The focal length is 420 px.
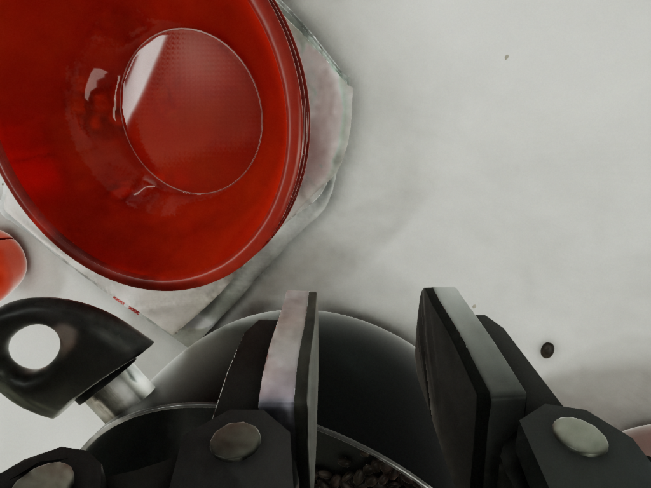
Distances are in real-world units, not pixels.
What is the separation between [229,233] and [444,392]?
165 millimetres

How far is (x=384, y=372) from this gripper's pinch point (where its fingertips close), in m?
0.122

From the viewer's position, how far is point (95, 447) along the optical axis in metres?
0.224

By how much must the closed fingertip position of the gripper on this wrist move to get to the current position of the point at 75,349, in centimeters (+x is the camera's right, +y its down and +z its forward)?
(-11.5, 2.7, 8.6)

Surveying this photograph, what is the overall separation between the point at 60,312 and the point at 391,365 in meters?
0.152

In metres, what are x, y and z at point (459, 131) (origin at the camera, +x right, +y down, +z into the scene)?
(0.069, -0.058, 0.213)

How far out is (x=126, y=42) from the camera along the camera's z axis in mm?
221

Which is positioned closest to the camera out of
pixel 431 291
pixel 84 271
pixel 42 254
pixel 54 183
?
pixel 431 291

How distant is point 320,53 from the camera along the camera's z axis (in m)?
0.199

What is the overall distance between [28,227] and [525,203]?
315 millimetres

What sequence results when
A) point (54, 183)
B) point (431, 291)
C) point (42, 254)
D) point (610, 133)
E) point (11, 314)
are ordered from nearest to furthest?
1. point (431, 291)
2. point (11, 314)
3. point (610, 133)
4. point (54, 183)
5. point (42, 254)

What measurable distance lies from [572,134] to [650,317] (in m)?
0.107

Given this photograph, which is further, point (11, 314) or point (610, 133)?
point (610, 133)

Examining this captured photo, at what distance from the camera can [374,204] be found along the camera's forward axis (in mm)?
236

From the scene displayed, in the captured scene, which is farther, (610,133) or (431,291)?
(610,133)

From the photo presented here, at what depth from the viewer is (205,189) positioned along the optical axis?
0.791 ft

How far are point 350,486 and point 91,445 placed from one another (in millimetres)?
180

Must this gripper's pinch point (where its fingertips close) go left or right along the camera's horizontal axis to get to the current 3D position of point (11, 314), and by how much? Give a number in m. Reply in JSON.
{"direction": "left", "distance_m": 0.139}

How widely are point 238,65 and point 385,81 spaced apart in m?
0.076

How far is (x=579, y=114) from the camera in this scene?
0.648 feet

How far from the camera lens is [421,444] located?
0.174 meters

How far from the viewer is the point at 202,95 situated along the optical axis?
223 millimetres

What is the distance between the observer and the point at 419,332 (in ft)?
0.287

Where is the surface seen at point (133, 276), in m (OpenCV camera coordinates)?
(-0.096, 0.016, 0.208)

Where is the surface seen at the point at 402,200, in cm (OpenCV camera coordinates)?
(4.3, -2.4, 23.2)

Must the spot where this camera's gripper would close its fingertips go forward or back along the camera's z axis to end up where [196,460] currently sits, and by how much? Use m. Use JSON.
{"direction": "back", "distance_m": 0.048}

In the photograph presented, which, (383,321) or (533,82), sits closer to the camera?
(533,82)
